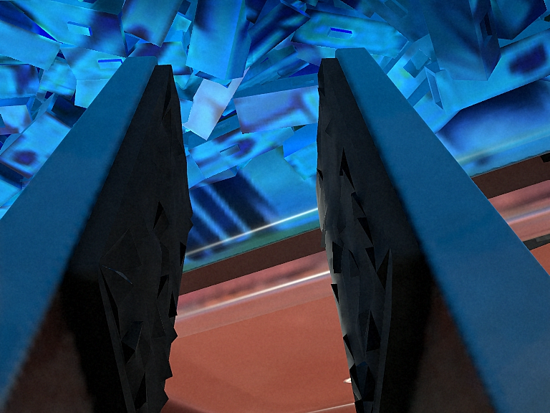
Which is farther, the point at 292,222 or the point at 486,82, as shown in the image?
the point at 292,222

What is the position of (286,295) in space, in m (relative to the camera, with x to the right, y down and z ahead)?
(0.003, 0.023, 0.146)

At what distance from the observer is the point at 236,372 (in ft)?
1.059

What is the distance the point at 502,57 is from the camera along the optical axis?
0.383ft

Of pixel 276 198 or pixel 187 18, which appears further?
pixel 276 198

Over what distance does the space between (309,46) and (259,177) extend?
0.126ft

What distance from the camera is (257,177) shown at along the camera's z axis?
154mm

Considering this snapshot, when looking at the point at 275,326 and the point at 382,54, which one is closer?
the point at 382,54

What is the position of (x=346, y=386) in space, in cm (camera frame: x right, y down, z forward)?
(4.4, 11.1, 35.2)

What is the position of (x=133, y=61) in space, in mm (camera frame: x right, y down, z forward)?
(-18, -18, 72)

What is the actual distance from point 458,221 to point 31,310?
2.8 centimetres

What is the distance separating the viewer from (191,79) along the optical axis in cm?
13.2

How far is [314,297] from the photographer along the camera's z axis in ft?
0.484

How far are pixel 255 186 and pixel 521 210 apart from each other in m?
0.066

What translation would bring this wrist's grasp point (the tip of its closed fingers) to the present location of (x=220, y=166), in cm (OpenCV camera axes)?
(-1.1, -0.1, 6.7)

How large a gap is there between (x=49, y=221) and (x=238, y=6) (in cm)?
7.8

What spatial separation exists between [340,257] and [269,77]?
3.38 inches

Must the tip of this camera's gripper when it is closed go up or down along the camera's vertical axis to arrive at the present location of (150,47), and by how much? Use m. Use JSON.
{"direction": "up", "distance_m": 0.024}

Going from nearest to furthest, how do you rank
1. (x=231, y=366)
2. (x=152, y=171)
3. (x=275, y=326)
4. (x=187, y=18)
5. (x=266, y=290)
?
(x=152, y=171), (x=187, y=18), (x=266, y=290), (x=275, y=326), (x=231, y=366)

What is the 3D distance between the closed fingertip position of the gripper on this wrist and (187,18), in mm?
49

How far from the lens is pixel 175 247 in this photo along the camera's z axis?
2.64 inches

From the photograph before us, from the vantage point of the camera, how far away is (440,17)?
10.8 cm

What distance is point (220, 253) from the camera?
159 millimetres

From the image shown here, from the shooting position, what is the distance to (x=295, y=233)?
0.502 ft

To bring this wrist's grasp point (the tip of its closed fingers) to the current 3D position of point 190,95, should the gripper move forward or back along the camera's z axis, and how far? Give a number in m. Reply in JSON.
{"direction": "forward", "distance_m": 0.052}

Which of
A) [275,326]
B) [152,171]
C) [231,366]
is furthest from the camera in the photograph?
[231,366]

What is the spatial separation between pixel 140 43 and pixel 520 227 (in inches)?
3.60
